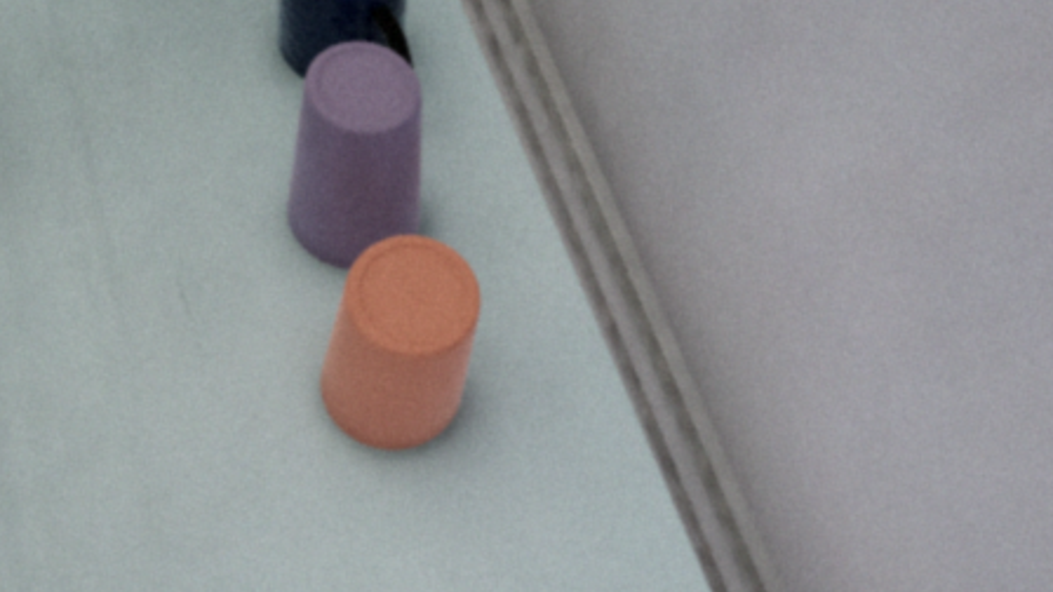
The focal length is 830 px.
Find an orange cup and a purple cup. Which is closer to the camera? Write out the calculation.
Orange cup: pixel (386, 304), depth ≈ 39.4 cm
Purple cup: pixel (377, 90), depth ≈ 43.8 cm
Compare the depths: 39.4 < 43.8
Closer: orange cup
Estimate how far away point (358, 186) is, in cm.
46.2
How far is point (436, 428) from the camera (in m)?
0.493
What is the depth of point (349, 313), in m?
0.389
